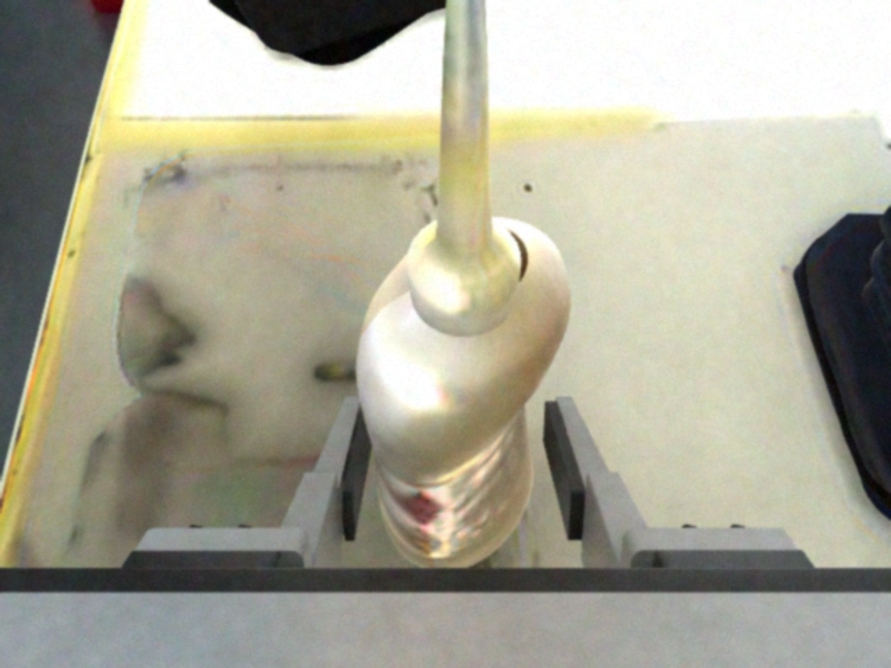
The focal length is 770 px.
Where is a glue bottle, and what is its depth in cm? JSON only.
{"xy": [475, 501], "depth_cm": 19.3}
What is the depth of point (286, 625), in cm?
10.0
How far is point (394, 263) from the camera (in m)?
0.306
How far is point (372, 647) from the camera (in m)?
0.096
